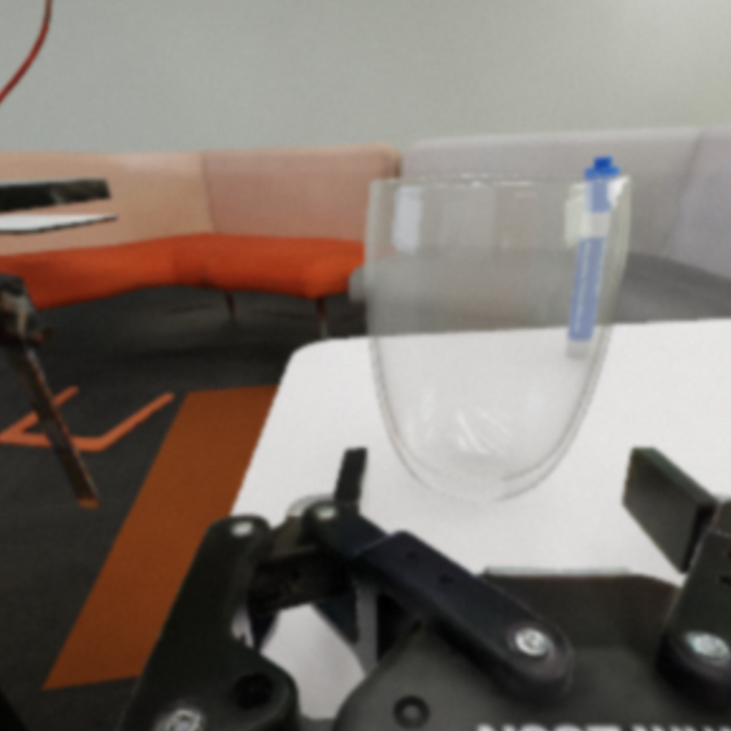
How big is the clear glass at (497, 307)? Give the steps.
Actual size ≈ 10.7 cm
Endpoints: (497, 174), (497, 500)
Size in pixels = 500 - 174 = 326 px
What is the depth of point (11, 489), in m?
1.300
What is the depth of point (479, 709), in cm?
6.8
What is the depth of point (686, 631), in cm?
7.3
